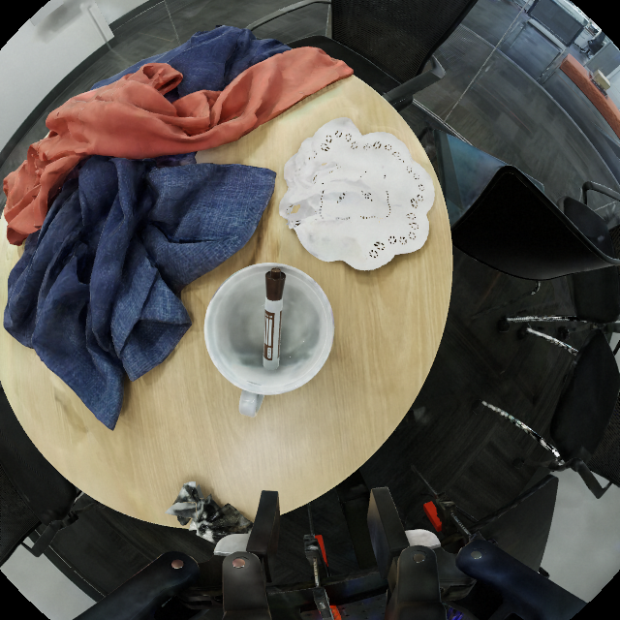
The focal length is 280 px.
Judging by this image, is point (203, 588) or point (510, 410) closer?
point (203, 588)

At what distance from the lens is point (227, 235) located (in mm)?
331

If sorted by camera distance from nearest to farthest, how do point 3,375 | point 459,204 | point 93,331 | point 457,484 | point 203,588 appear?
point 203,588 < point 93,331 < point 3,375 < point 459,204 < point 457,484

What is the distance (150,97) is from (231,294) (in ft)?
0.937

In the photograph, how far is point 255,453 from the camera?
32.0 centimetres

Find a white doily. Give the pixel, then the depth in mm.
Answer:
(348, 248), 342 mm

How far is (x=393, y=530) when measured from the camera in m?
0.073

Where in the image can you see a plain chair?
(511, 201)

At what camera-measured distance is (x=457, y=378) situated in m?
1.064

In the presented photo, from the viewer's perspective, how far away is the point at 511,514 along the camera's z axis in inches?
10.06

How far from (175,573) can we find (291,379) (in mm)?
232

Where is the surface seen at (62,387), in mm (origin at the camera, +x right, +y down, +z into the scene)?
(-396, 125, 309)

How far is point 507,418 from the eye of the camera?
884 mm

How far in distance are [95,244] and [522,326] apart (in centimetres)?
156.8

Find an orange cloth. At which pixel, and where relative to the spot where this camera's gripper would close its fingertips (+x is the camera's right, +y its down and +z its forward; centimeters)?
(174, 130), offset (-18.1, -31.9, 17.6)

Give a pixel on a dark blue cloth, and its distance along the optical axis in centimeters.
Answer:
[111, 241], 26.3 centimeters

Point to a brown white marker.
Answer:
(272,326)

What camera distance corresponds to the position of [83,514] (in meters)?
0.911

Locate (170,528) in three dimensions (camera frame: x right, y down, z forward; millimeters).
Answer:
(-680, 1069, 947)

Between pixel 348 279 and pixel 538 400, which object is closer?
pixel 348 279

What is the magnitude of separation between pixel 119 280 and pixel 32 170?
378 mm

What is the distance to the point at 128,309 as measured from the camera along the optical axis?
0.954 feet
